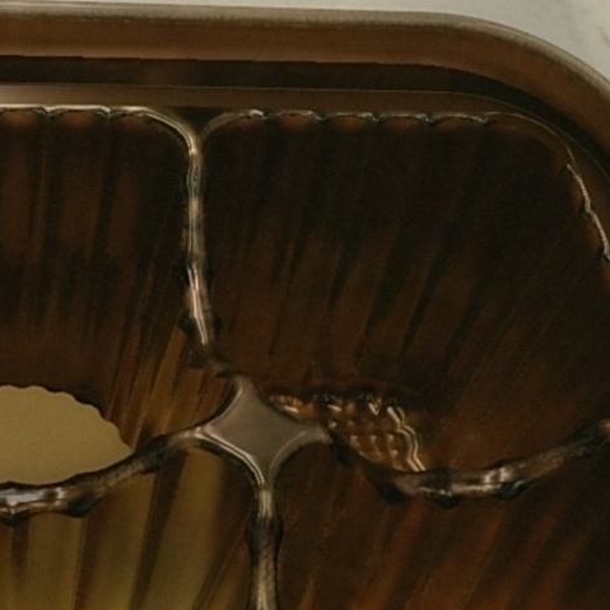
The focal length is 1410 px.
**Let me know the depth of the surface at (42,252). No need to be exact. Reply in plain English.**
16 centimetres from the camera.

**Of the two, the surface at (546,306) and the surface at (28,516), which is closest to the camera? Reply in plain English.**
Looks like the surface at (28,516).

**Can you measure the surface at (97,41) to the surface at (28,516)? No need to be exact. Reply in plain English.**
Approximately 5 centimetres.

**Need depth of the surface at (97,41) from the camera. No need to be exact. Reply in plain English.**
Maybe 15 centimetres.

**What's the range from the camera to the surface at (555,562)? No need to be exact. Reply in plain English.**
15 centimetres, roughly.

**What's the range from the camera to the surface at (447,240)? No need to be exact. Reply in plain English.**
Close to 18 centimetres.

